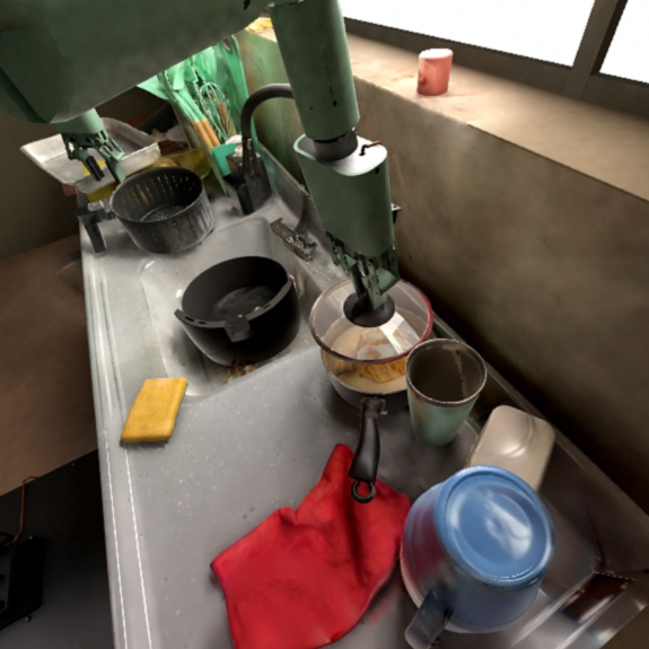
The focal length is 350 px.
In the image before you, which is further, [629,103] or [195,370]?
[195,370]

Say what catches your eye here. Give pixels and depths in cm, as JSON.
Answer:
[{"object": "air fryer pan", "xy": [251, 308], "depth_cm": 83.6}, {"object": "blue thermos", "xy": [424, 638], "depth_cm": 22.5}, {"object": "red cloth", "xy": [324, 552], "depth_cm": 39.8}, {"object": "glass lid", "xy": [365, 332], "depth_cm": 45.4}, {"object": "green tumbler", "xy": [448, 365], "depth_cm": 43.7}, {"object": "black air fryer basket", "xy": [196, 203], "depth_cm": 83.7}]

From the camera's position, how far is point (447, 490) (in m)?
0.220

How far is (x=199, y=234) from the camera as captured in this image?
0.881m

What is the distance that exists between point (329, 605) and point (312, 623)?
24 millimetres

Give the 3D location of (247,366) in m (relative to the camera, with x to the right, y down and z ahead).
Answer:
(-0.162, 0.091, 0.740)

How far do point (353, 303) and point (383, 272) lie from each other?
7.9 cm

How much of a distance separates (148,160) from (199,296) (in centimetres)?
42.6

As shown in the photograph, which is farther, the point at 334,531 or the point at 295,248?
the point at 295,248

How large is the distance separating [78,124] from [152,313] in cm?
39.6

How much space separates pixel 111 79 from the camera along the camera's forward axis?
9.3 cm

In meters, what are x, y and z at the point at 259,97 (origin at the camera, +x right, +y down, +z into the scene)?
(-0.115, -0.401, 0.640)

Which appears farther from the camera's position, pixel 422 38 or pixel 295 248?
pixel 295 248

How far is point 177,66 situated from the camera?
2.561 feet

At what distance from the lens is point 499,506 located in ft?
0.698

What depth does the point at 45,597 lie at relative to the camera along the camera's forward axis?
812mm

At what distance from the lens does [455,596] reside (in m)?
0.215

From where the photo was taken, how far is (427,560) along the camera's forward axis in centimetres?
23.0
